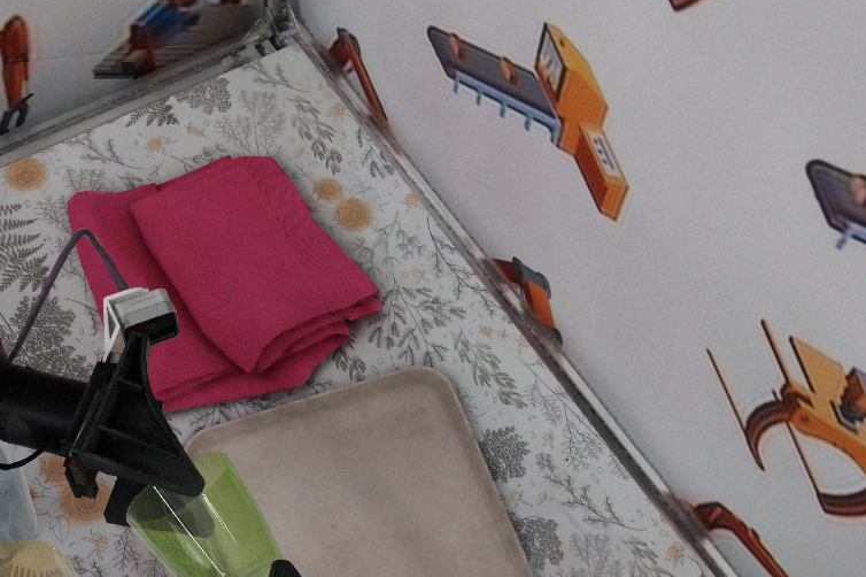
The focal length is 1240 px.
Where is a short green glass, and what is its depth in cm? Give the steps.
Pixel: (234, 537)
Edges: (164, 564), (258, 504)
Size in pixels = √((258 − 164)² + (564 − 504)²) = 112 px
True size ≈ 7.5 cm
Depth = focal length × true size / size in pixels = 1240 × 7.5 / 112 = 83.0 cm
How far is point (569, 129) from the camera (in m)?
1.08
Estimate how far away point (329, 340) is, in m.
1.25
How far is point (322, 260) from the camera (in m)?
1.26
